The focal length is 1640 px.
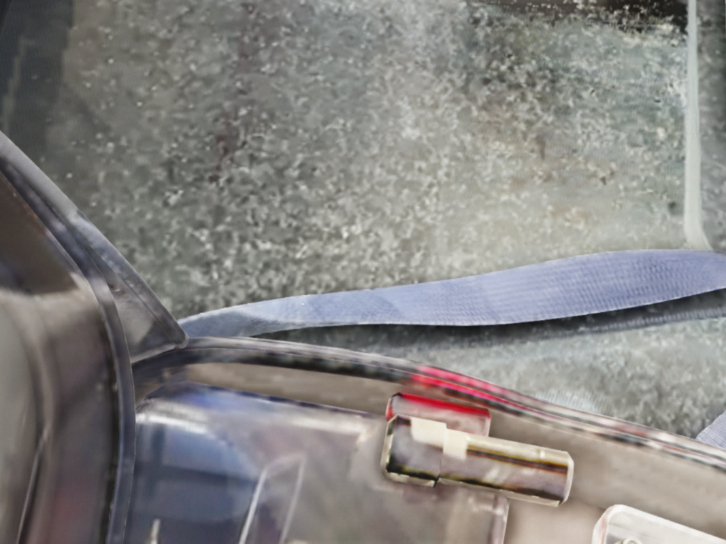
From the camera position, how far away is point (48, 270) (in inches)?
15.74

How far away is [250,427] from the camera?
1.416 feet

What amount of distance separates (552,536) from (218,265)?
0.154 metres

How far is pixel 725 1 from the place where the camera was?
0.589 meters

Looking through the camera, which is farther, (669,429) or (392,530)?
(669,429)

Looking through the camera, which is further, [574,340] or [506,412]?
[574,340]

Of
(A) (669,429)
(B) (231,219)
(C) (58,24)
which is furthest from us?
(C) (58,24)

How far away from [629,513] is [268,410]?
9.8 centimetres

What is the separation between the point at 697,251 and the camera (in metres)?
0.522

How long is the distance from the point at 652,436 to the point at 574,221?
0.467ft

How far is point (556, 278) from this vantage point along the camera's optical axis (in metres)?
0.524

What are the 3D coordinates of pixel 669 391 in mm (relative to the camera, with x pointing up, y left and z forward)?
(-37, -96, 511)

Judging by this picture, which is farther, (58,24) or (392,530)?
(58,24)

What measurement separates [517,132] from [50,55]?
171mm

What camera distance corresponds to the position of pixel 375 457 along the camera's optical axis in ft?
1.402

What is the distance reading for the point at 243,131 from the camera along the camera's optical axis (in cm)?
57.0

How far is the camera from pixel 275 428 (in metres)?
0.431

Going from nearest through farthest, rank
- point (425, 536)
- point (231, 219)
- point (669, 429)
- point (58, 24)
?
point (425, 536)
point (669, 429)
point (231, 219)
point (58, 24)

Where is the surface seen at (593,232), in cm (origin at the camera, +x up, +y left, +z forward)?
(1.3, -7.6, 54.2)

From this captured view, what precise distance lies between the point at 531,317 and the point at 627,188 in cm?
6.7

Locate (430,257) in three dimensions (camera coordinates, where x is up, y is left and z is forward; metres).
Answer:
(0.005, -0.022, 0.540)

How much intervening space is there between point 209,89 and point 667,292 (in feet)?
0.586

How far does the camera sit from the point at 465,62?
581 mm
